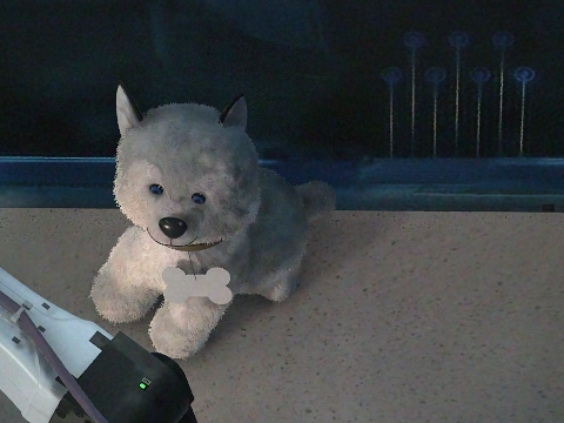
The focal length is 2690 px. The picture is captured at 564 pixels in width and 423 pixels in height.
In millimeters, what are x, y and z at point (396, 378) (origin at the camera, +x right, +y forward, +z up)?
(90, 2109, -131)

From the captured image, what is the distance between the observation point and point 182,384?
1.730 metres

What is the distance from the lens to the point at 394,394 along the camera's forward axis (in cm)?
209.8

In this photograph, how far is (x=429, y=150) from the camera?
229.3cm

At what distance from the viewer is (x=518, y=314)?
7.070 ft

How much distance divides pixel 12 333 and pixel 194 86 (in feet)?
1.903

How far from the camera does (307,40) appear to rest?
220.8cm

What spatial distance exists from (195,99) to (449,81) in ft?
0.701

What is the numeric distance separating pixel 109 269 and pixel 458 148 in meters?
0.348

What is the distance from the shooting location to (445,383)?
6.905 feet

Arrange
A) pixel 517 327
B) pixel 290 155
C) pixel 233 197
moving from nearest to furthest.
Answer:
pixel 233 197, pixel 517 327, pixel 290 155

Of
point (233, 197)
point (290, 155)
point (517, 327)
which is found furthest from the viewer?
point (290, 155)

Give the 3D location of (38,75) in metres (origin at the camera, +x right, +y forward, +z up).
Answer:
(-0.204, 2.248, 0.113)

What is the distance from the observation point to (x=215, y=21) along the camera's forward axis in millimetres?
2198

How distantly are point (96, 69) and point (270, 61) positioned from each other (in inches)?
5.74

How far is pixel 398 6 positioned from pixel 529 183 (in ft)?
0.760

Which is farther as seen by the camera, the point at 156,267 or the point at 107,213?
the point at 107,213

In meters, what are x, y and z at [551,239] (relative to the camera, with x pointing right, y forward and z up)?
(0.222, 2.214, -0.023)

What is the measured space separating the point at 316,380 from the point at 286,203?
0.468 feet

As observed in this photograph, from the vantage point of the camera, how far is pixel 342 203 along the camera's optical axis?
2343 millimetres

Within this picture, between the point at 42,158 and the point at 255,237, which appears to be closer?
the point at 255,237

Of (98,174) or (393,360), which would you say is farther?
(98,174)

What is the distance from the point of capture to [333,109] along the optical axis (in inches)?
89.09
